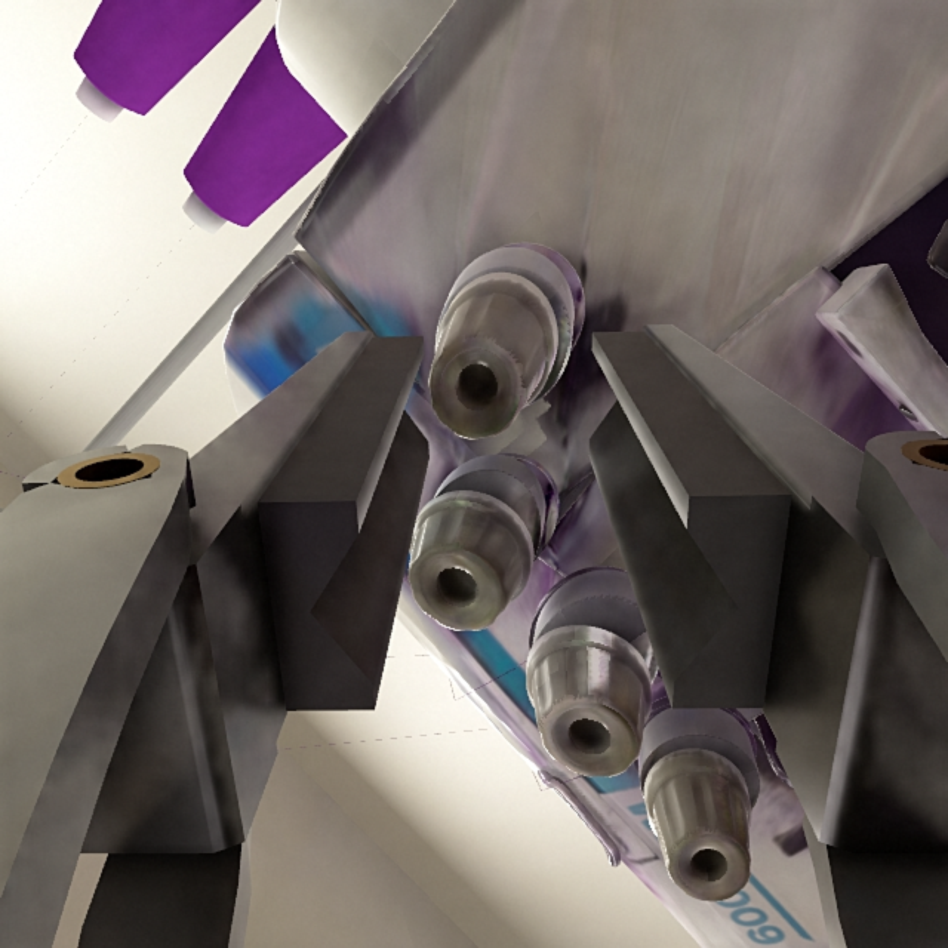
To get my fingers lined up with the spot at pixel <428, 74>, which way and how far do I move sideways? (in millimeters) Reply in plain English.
Taken left-right from the claw, the spot at pixel <428, 74> is located 15 millimeters to the left.
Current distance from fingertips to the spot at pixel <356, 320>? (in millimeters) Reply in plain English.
The spot at pixel <356, 320> lies roughly 57 millimeters from the fingertips.
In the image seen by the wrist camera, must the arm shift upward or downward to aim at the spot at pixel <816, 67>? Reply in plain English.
In the wrist camera frame, the gripper points at the spot at pixel <816, 67> by going up.
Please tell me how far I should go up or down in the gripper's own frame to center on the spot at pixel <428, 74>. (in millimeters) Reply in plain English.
Aligning the fingers with the spot at pixel <428, 74>, as seen in the wrist camera, takes a vertical move of 48 millimeters up.
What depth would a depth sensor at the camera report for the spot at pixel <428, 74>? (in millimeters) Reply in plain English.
The depth at the spot at pixel <428, 74> is 146 millimeters.
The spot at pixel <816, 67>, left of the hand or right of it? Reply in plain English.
To reach the spot at pixel <816, 67>, the hand has to go right.
